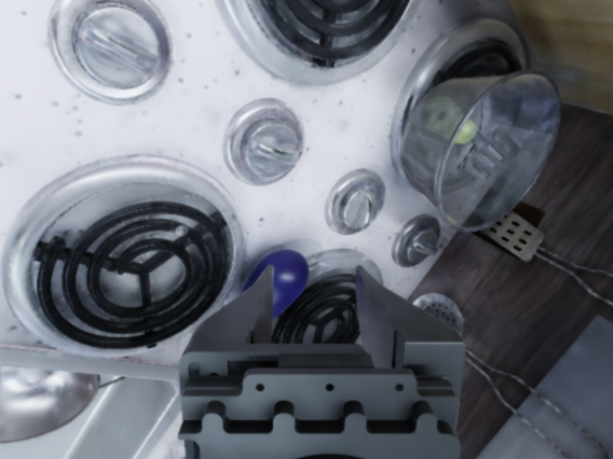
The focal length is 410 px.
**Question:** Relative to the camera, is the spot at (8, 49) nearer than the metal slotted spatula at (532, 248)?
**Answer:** Yes.

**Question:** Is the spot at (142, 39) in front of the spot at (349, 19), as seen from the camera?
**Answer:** Yes.

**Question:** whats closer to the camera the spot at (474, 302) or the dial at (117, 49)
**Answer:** The dial at (117, 49).

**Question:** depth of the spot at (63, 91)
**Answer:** 183 millimeters.

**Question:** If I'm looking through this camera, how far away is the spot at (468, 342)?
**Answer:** 365 millimeters.

